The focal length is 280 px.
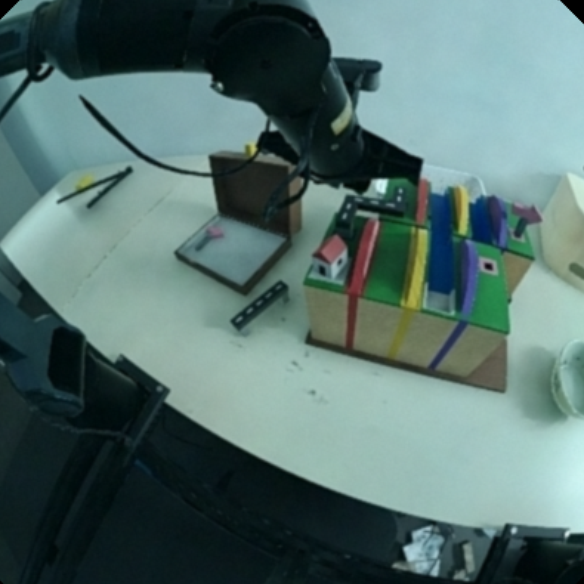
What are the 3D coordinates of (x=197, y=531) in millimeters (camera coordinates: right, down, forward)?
(-120, 304, 246)

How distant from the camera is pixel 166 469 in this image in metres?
0.311

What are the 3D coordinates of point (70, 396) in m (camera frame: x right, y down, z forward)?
(-0.221, 0.103, 0.200)

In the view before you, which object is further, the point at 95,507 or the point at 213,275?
the point at 213,275

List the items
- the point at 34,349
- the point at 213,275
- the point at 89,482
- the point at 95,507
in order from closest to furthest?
the point at 34,349 → the point at 95,507 → the point at 213,275 → the point at 89,482

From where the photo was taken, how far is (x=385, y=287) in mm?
269

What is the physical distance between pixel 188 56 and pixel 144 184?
0.928 meters

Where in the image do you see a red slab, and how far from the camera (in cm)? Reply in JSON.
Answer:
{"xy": [364, 262], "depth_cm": 26.8}

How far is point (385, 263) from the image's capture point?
0.946 feet

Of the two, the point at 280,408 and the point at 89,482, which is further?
the point at 89,482

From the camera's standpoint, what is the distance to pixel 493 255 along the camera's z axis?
0.275 m

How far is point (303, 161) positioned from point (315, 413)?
288 millimetres

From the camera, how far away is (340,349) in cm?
36.6

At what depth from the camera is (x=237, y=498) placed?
68.8cm

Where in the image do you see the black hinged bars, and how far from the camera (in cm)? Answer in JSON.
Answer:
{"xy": [126, 173], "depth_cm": 92.5}

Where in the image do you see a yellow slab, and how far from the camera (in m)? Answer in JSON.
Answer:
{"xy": [420, 256], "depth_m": 0.254}

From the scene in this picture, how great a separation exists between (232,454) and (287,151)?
1.073 m

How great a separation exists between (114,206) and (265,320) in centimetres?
74.1

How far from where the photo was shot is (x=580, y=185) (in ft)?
1.099

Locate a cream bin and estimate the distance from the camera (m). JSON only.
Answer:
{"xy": [577, 218], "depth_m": 0.302}

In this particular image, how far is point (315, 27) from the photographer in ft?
0.266
